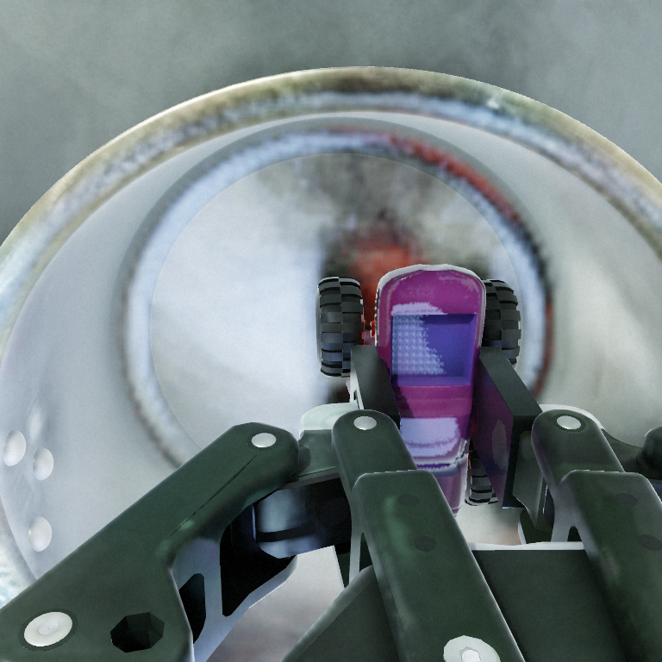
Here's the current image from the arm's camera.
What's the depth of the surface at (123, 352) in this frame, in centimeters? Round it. 20 centimeters
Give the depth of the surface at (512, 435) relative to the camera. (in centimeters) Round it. 13 centimeters
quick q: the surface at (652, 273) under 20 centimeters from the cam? yes
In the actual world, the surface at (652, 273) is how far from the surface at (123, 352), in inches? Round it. 6 inches
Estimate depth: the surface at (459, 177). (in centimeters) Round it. 19 centimeters
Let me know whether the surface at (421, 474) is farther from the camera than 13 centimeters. no
